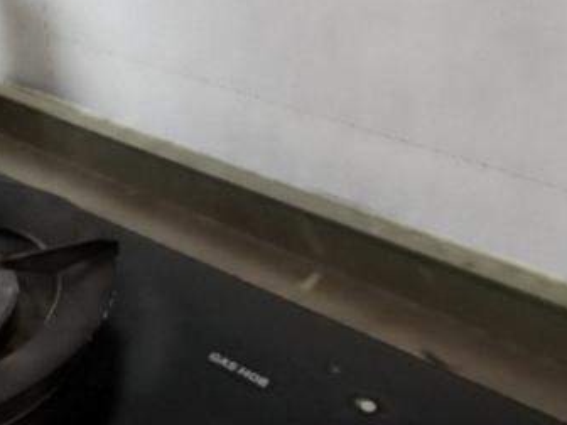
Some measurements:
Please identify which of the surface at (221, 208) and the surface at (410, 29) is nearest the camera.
The surface at (410, 29).
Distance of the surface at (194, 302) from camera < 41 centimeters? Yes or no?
No.
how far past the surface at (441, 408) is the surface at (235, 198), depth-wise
13.7 centimeters.
